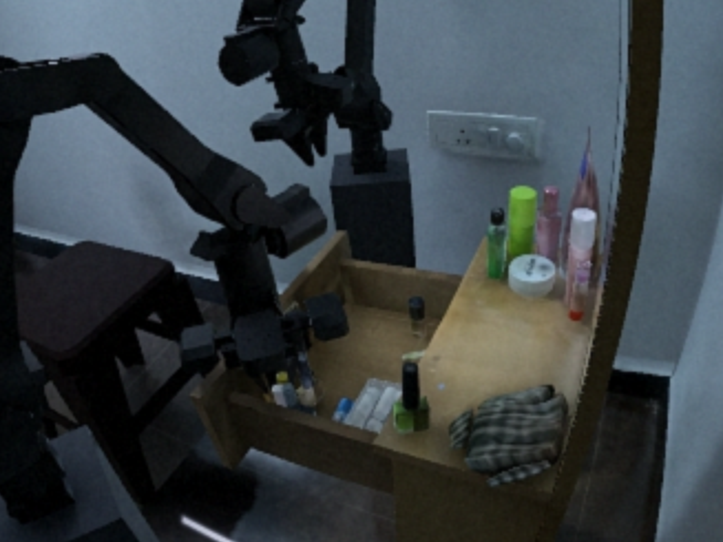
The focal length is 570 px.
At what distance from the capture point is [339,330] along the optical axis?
23.97 inches

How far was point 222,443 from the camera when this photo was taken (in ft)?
2.157

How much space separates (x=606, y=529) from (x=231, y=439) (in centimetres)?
81.1

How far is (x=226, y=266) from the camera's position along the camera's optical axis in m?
0.551

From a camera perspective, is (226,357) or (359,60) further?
(359,60)

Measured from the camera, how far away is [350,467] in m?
0.616

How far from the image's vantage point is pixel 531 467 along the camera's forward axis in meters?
0.446

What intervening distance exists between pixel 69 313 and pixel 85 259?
0.674 feet

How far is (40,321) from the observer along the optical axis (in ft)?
3.304

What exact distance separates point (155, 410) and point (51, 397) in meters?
0.541

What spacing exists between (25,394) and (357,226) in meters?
0.695

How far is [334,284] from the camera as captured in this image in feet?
2.859

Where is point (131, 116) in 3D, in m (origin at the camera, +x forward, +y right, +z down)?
(0.412, -0.181, -0.123)

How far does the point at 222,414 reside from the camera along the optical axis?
652mm

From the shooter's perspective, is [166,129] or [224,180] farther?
[224,180]

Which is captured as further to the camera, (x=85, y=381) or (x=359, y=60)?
(x=85, y=381)

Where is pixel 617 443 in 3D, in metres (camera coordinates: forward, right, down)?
(1.178, 0.594, 0.393)

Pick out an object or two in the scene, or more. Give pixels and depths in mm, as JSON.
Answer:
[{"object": "pink perfume bottle", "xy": [551, 242], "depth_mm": 690}, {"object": "checked cloth", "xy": [520, 452], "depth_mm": 454}, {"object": "green bottle", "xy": [498, 251], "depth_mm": 675}]
